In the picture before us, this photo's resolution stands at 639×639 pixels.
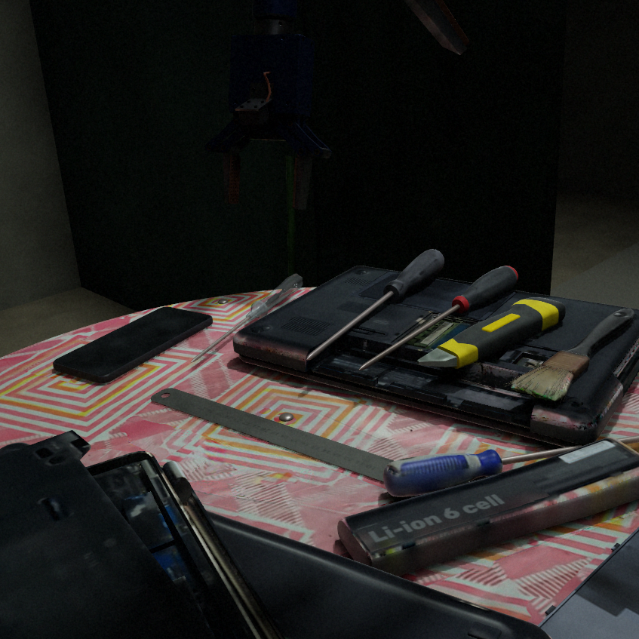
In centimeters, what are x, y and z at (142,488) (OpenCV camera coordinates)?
(-10.7, 10.2, 45.9)

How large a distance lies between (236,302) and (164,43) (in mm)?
1356

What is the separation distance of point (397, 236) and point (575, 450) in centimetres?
97.2

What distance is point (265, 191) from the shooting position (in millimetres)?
1861

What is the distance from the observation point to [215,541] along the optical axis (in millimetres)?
428

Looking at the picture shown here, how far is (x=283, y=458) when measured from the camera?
564 mm

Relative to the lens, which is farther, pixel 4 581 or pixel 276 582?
pixel 276 582

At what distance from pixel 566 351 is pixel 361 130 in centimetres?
89.2

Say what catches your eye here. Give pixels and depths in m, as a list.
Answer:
- black phone (96, 362): 0.716 m
- black laptop battery (412, 521): 0.452 m
- paint brush (562, 365): 0.582 m
- steel ruler (270, 431): 0.596 m
- dark grey handled screwdriver (417, 267): 0.772 m
- clear handled screwdriver (267, 304): 0.821 m

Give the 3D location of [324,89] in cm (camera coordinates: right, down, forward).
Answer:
(0.9, -43.5, 141.3)

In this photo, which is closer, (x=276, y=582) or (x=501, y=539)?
(x=276, y=582)

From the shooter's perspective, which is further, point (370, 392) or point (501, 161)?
point (501, 161)

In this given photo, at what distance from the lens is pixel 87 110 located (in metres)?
2.38

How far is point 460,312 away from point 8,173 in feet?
7.29

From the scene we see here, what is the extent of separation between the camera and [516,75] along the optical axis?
123.7 centimetres

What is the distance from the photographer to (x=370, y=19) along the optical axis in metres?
1.32

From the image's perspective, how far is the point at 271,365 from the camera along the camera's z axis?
0.69 metres

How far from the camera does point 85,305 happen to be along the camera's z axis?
8.624 ft
